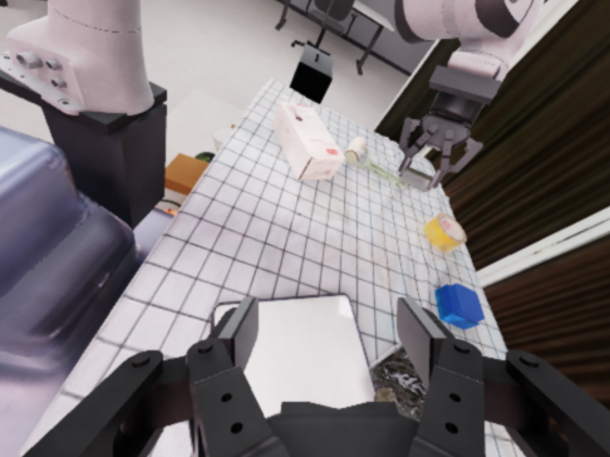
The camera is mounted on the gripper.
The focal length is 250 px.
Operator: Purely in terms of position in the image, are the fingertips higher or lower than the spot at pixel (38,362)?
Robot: higher
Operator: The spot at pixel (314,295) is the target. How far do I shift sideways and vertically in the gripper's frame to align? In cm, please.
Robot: left by 0.9, down by 11.4
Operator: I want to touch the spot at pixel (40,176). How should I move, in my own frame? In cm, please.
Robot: left by 38.7, up by 7.9, forward by 21.2
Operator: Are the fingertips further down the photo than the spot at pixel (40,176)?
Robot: yes
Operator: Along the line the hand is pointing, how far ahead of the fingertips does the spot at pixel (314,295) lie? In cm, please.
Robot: 26.5
